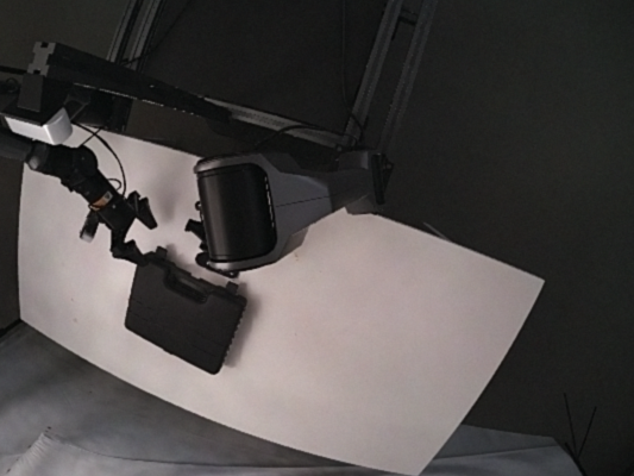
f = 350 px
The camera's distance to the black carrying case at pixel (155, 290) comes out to 0.713 meters.
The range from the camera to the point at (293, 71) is 0.675 meters.
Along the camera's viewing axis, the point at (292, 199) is 0.284 meters out.
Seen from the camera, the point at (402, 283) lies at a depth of 0.729 meters.
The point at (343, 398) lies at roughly 0.805 meters from the camera.
